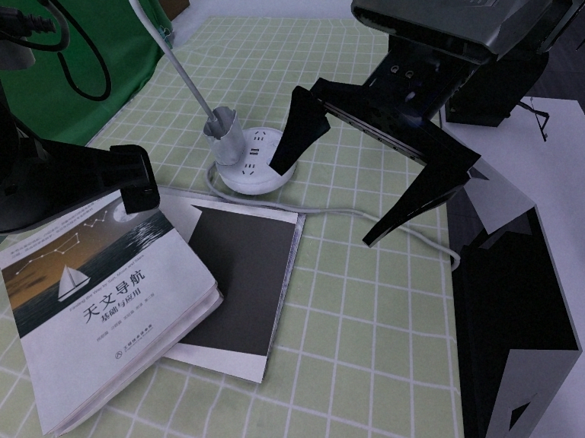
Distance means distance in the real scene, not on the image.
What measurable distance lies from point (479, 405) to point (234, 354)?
2.507 feet

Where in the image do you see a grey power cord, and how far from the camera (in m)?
(217, 191), 0.356 m

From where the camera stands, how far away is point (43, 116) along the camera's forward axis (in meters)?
0.400

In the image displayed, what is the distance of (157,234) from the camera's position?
0.294m

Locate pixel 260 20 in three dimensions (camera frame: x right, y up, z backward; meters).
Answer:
(-0.098, 0.619, -0.697)

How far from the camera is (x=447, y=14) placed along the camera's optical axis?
0.098 metres

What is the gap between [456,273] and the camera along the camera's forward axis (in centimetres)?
86.2

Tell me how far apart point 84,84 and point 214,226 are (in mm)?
429

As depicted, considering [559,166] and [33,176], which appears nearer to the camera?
[33,176]

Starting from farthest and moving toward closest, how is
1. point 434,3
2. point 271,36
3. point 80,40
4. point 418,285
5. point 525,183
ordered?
point 271,36 > point 80,40 > point 525,183 > point 418,285 > point 434,3

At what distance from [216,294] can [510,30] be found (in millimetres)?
292

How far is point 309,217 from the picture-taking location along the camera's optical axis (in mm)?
338

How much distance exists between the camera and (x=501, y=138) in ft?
1.293

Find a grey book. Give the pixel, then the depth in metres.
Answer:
(292, 253), 0.307 metres

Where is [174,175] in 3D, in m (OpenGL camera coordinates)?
(-0.211, 0.078, -0.399)

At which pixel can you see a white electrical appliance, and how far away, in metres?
[238,166], 0.356 metres

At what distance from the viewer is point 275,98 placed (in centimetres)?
49.1

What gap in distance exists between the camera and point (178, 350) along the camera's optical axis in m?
0.255

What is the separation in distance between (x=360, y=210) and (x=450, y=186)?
0.201 m

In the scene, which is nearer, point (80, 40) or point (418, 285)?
point (418, 285)

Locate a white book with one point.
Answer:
(112, 300)
